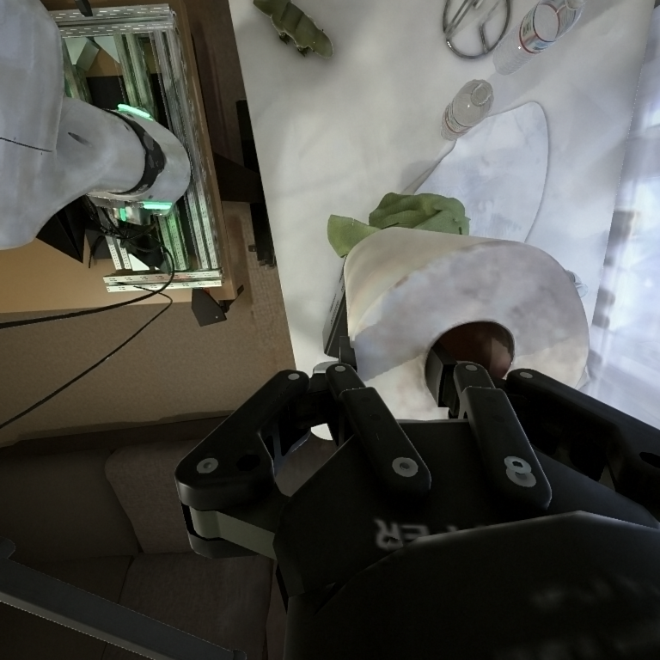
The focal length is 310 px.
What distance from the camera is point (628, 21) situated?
0.587 m

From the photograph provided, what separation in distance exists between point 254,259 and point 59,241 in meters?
0.888

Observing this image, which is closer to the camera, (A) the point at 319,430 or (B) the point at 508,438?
(B) the point at 508,438

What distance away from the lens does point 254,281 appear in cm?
150.9

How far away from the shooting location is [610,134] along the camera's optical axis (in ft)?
2.143

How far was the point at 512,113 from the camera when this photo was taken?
634 millimetres

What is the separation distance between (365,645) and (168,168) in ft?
2.218

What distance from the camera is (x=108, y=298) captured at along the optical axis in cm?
77.1

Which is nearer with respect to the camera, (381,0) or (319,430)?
(381,0)

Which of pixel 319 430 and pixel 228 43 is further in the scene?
pixel 228 43

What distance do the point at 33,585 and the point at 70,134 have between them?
20.45 inches

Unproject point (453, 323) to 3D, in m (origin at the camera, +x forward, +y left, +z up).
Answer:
(0.145, -0.059, 0.003)

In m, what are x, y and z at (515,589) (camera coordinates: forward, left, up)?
(0.031, -0.019, -0.026)

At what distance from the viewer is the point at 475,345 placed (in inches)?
7.36

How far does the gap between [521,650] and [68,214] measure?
2.751 ft

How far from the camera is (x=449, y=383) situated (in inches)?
5.11

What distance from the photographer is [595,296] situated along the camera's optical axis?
78.1 centimetres
